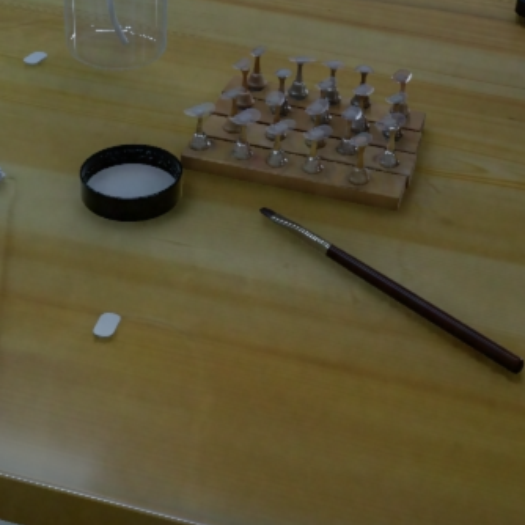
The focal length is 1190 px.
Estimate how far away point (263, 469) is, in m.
0.44
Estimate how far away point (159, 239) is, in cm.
54.8
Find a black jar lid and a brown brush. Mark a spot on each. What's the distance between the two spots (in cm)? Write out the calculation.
Black jar lid: at (154, 172), depth ≈ 58.9 cm
Brown brush: at (453, 326), depth ≈ 50.3 cm
Offset across the image ≈ 15.5 cm
Depth offset = 58.9 - 50.3 = 8.6 cm
Total distance = sqrt(offset across the image^2 + depth offset^2) = sqrt(15.5^2 + 8.6^2) = 17.7 cm
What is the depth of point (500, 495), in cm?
43.5
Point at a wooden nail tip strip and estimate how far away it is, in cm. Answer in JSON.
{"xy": [387, 186], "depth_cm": 58.6}
